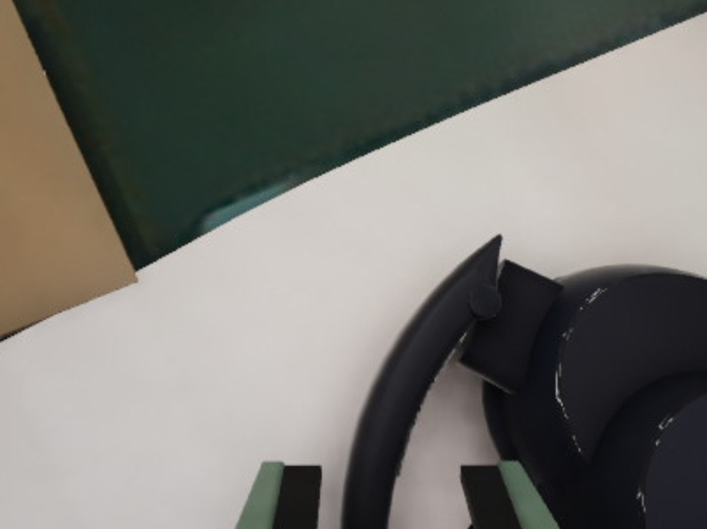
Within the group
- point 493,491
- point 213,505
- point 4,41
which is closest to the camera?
point 493,491

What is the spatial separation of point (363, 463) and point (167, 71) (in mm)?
133

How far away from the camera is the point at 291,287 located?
18.3 cm

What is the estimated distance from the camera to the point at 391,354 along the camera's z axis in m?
0.149

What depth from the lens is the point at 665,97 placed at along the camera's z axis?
211 millimetres

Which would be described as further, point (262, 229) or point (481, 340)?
point (262, 229)

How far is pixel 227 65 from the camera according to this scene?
0.203 metres

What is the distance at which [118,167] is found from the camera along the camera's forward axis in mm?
192

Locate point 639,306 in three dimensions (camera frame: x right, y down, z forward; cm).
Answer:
(6.7, 1.0, 15.1)

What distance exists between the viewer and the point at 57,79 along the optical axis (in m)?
0.196

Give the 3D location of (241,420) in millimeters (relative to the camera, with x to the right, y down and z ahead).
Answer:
(-30, 42, 173)

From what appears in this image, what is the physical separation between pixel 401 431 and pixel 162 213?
9.6cm

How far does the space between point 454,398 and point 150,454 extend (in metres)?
0.082

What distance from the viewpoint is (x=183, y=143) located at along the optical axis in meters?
0.196

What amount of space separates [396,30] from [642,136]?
0.087 metres

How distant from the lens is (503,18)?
21.9cm

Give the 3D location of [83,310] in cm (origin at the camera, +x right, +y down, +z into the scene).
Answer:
(-7.3, 1.2, 17.5)

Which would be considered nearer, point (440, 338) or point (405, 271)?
point (440, 338)

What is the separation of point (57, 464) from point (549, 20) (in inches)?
8.04

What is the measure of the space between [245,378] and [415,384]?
0.053 meters

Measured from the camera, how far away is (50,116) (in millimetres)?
185

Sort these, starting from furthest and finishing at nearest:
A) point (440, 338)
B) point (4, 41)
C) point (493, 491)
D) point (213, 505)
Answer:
point (4, 41), point (213, 505), point (440, 338), point (493, 491)

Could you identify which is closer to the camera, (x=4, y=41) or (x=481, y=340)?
(x=481, y=340)
